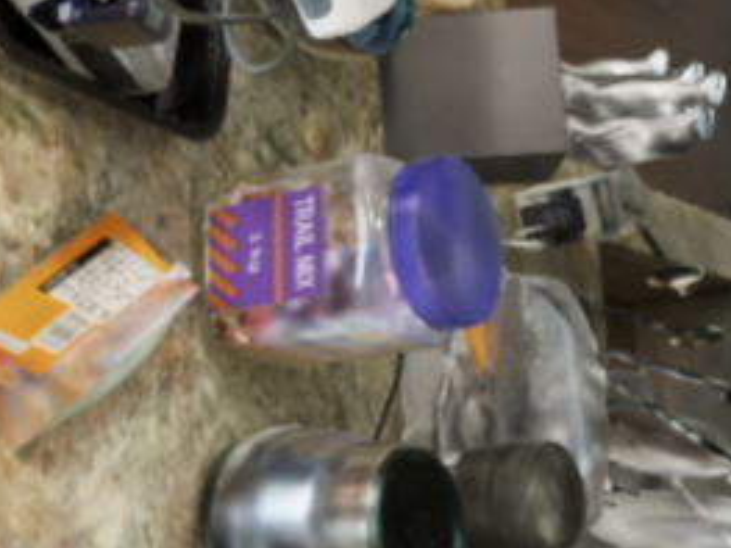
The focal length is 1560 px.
Q: Is the orange food package at pixel <62, 349> in front of the spot at pixel <649, 82>, as seen from the camera?
(A) No
(B) Yes
A: (B) Yes
Q: Between the silver utensil at pixel <654, 101> and the clear jar at pixel <259, 248>, which is at greater depth?
(A) the clear jar
(B) the silver utensil
A: (B) the silver utensil
Q: What is the depth value of the spot at pixel <610, 123>?
(A) 22.8 centimetres
(B) 75.3 centimetres
(C) 137.0 centimetres
(D) 41.4 centimetres
A: (C) 137.0 centimetres
Q: Which would the camera see as farther away: the spot at pixel <726, 232> or the spot at pixel <54, 493>?
(A) the spot at pixel <726, 232>
(B) the spot at pixel <54, 493>
A: (A) the spot at pixel <726, 232>
Q: What's the range from the camera to the spot at pixel <284, 34>?
(A) 250.8 centimetres
(B) 116.3 centimetres
(C) 1167.9 centimetres
(D) 541.3 centimetres
A: (B) 116.3 centimetres
Q: depth check: the spot at pixel <307, 379> beyond the spot at pixel <20, 221>?
(A) No
(B) Yes
A: (B) Yes
Q: Using depth, how far is the silver utensil at pixel <654, 101> from the orange food package at pixel <62, 349>?
(A) 18.2 centimetres
(B) 67.4 centimetres
(C) 35.0 centimetres
A: (B) 67.4 centimetres
